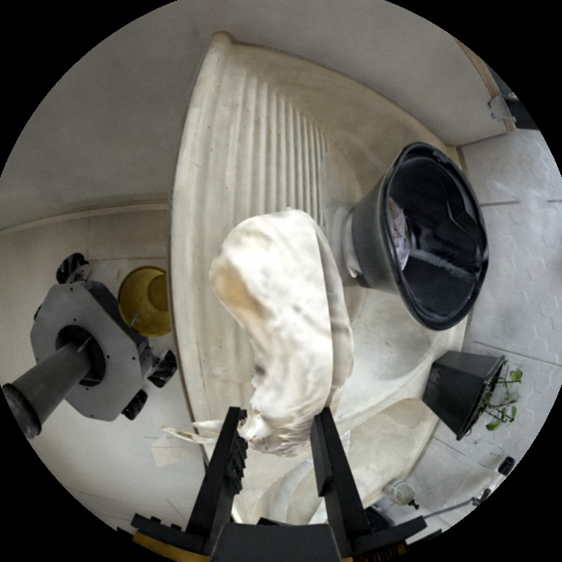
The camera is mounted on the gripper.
**Between the soap bottle near (394, 485) and the black bucket near (427, 191), how far is it?**
82.3 cm

**I'd like the distance from the camera to the cream cloth near (287, 319).**
8.9 cm

**Which is nearer to us in this shot, the surface at (298, 337) or the black square plant pot near (445, 391)?**
the surface at (298, 337)

**Let me know the depth of the black bucket near (427, 191).**
28.5 cm

**What distance is the soap bottle near (394, 485) from the camera at?**
34.8 cm

**depth of the surface at (140, 268)**
58.5 cm

